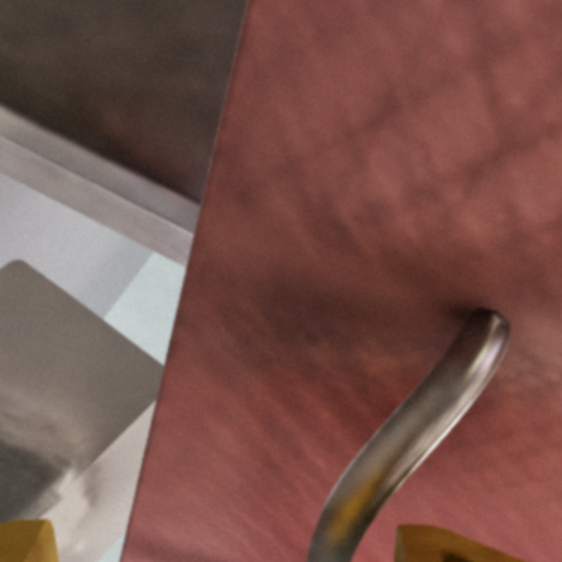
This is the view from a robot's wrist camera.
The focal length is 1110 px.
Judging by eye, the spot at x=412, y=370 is 5 in from the camera.
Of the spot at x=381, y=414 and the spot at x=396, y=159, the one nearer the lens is the spot at x=396, y=159.
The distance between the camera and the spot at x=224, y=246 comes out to 5 in.
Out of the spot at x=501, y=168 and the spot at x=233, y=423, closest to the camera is the spot at x=501, y=168.
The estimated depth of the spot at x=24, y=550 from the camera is 5 in.
